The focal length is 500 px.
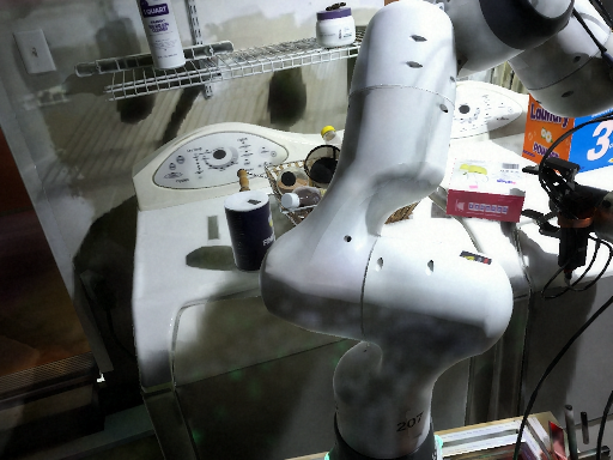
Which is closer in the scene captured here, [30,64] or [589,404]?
[589,404]

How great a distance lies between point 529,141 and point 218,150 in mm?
795

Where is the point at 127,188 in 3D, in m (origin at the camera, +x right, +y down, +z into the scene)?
(-0.561, -0.130, 1.566)

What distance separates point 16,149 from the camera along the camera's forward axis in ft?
4.643

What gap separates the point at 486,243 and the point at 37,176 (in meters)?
1.251

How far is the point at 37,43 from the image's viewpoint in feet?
4.343

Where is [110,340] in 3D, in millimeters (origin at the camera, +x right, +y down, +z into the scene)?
(-697, 394, 1778)

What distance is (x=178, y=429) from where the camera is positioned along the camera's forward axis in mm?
886

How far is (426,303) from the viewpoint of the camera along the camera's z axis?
438 millimetres

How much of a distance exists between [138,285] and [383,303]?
64.6 centimetres

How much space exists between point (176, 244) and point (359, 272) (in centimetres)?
71.2

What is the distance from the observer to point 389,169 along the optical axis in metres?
0.469

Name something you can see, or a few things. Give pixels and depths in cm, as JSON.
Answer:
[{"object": "white jar", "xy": [346, 35], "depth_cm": 126.7}, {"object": "white cleaner can", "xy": [162, 14], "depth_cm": 121.0}, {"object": "dark blue salt canister", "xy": [256, 215], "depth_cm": 90.6}]

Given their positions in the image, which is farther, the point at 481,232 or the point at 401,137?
the point at 481,232

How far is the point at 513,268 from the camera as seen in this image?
38.33 inches

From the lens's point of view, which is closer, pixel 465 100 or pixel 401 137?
pixel 401 137

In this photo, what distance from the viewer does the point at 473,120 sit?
4.662ft

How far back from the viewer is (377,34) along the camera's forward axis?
0.498m
